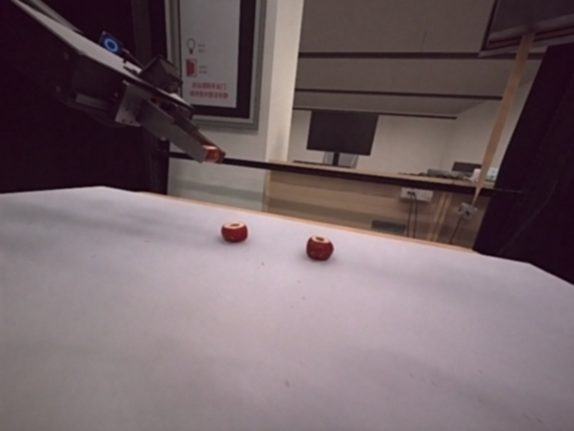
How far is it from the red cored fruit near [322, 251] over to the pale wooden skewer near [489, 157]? 14.7 centimetres
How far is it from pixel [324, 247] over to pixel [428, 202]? 134.3 centimetres
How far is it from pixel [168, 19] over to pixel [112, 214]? 175.1 centimetres
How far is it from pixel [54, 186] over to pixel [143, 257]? 149.9 centimetres
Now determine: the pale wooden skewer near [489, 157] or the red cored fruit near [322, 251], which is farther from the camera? The red cored fruit
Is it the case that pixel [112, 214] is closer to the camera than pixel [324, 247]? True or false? False
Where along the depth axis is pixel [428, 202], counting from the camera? 121.0 centimetres
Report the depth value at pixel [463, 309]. 15.3 centimetres
